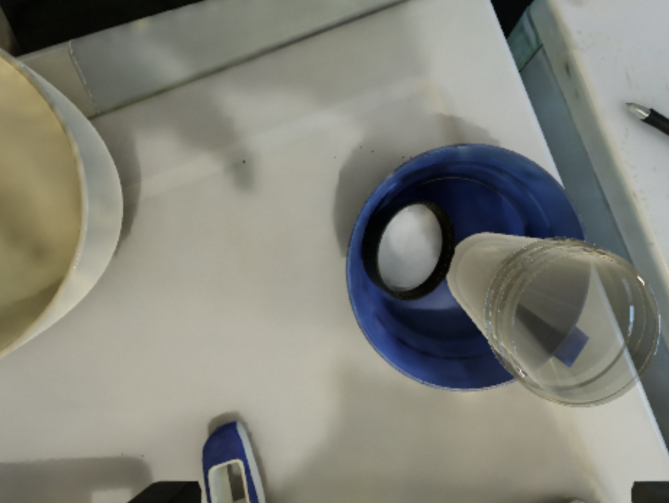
The range from the camera to the black pen @ (x=658, y=121) is 20.2cm.
The surface at (x=332, y=18) is at a depth of 18.2cm.
Between the round lid @ (x=411, y=241) and the clear container @ (x=575, y=302), the object deeper in the scene is the round lid.
